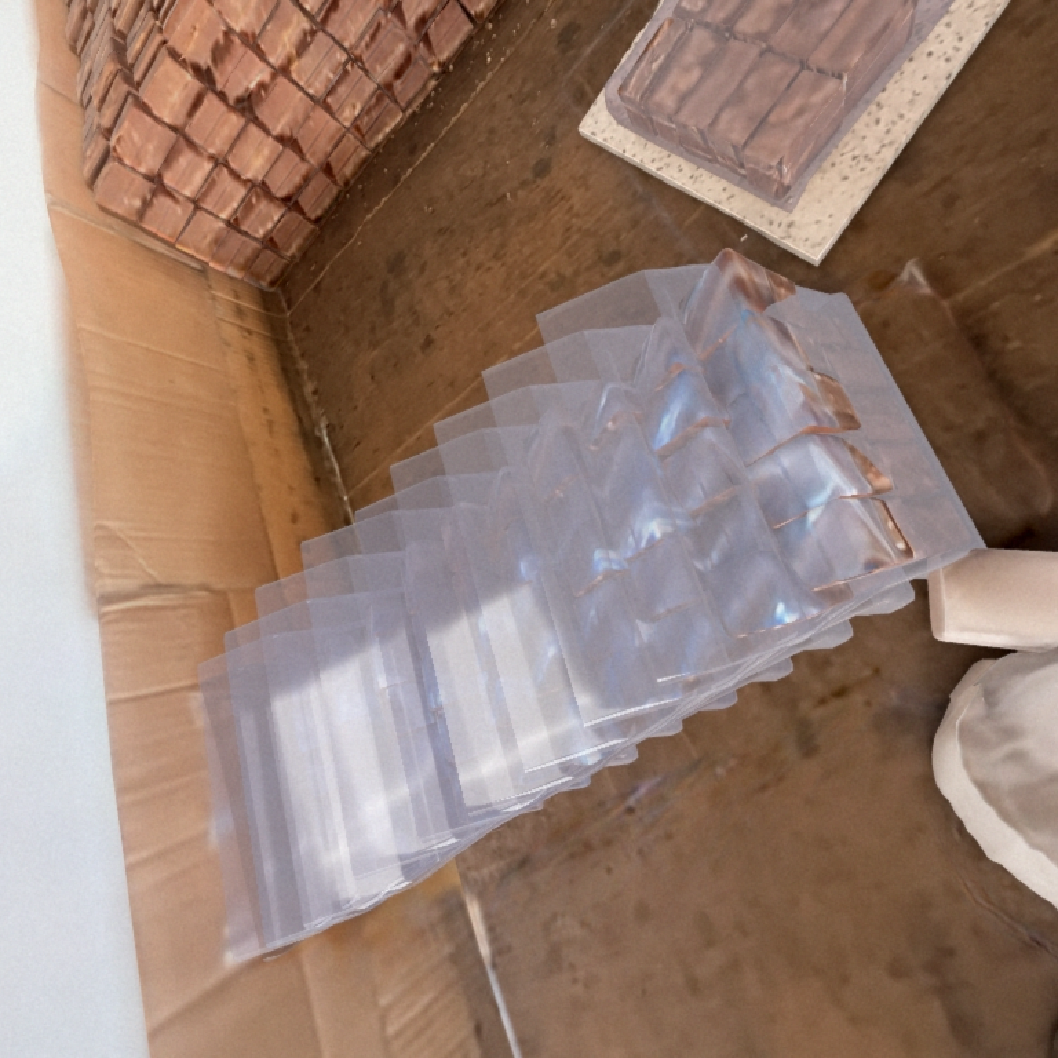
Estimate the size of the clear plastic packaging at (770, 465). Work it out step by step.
Physical span ≈ 16.2 cm
Opposite edges: (700, 264), (826, 626)
Span in the image = √((826 - 700)² + (626 - 264)²) = 383 px
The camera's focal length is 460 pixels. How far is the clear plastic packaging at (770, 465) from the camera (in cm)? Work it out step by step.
Depth = focal length × physical span / span in the image = 460 × 16.2 / 383 = 19.5 cm
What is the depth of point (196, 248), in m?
0.516
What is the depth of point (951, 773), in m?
0.222
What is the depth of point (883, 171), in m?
0.279
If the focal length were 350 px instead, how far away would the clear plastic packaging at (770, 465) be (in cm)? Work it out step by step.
Depth = focal length × physical span / span in the image = 350 × 16.2 / 383 = 14.8 cm
